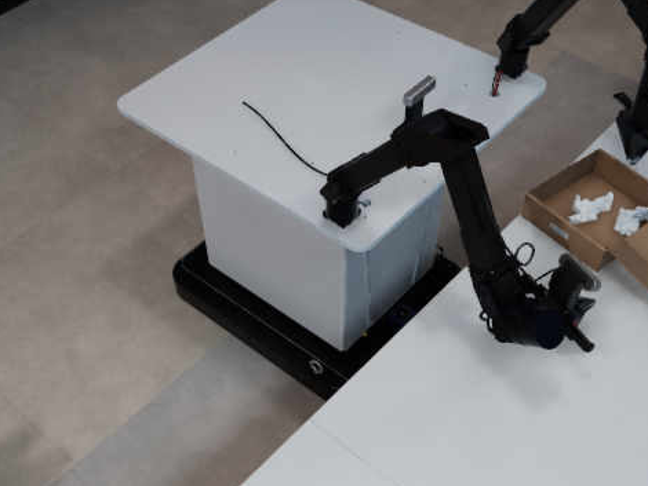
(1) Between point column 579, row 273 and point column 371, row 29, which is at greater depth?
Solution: point column 371, row 29
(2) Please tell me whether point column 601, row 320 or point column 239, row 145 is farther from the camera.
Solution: point column 239, row 145
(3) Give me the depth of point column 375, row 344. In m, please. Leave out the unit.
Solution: 2.16
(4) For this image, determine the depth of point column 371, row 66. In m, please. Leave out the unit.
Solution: 1.95
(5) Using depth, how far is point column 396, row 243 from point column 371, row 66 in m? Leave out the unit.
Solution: 0.42
